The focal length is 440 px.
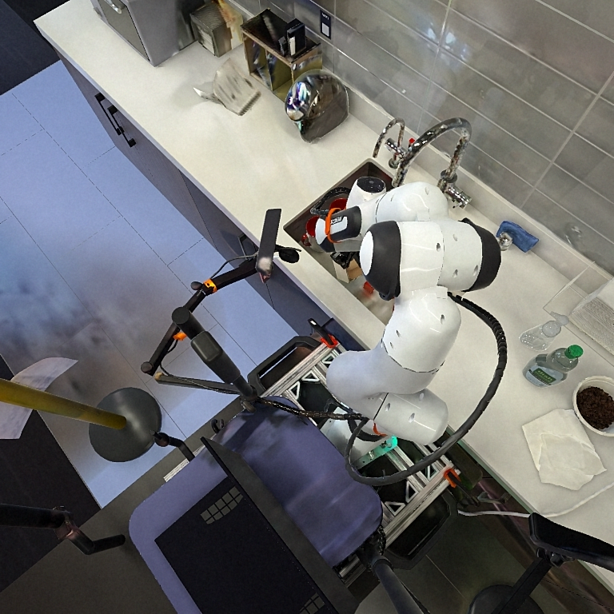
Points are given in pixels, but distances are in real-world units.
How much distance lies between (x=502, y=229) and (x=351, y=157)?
56.2 centimetres

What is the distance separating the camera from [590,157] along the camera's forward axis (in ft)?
3.359

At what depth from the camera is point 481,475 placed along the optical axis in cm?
116.2

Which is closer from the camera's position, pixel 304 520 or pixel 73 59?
pixel 304 520

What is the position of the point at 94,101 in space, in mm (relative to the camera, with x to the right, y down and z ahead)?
(-1024, -993, 2110)

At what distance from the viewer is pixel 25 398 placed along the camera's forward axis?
4.378ft

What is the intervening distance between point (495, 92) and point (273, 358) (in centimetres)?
91.5

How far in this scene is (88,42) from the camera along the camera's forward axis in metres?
1.820

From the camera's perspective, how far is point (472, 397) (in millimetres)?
1201

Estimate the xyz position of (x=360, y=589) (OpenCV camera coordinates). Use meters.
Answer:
(0.131, 0.696, 1.078)

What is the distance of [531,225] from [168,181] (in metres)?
1.545

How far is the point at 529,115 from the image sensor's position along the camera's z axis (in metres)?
1.072

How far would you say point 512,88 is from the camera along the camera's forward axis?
1060 millimetres

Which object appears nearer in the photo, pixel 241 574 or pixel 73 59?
pixel 241 574

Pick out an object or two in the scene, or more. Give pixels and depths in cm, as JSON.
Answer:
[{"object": "laptop computer", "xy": [228, 527], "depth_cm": 93.2}, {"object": "white napkins", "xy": [568, 456], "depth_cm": 112.8}]

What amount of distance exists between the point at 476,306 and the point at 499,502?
746 millimetres

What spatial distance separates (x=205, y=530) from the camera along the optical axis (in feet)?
3.065

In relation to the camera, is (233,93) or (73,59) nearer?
(233,93)
